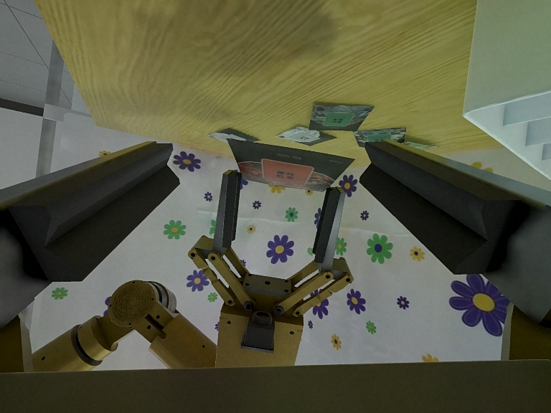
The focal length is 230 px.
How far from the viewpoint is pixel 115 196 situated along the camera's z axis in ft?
0.239

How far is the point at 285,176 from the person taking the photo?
185 mm

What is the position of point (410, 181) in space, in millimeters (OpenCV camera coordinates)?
(45, -9, 78)

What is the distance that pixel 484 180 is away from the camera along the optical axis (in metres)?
0.057

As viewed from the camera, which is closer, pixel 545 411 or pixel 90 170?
pixel 545 411

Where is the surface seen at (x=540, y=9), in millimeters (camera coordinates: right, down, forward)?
(133, -99, 116)

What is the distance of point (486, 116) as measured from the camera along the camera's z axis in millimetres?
158

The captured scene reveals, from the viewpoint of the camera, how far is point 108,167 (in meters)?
0.071

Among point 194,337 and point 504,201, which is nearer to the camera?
point 504,201

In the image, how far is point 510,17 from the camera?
0.125 metres

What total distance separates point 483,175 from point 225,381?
7.5 centimetres

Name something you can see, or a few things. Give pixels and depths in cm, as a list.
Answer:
- red tea bag (309, 173): 17.2 cm
- white tea bag (319, 137): 42.3 cm
- green tea bag (319, 112): 32.0 cm

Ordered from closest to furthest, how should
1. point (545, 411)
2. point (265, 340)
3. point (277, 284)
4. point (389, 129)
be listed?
point (545, 411), point (265, 340), point (277, 284), point (389, 129)

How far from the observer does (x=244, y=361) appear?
24.0 cm

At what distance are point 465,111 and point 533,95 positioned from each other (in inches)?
1.07

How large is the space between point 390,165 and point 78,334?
0.537 meters

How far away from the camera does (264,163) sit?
167 mm

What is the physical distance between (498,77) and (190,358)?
449 millimetres
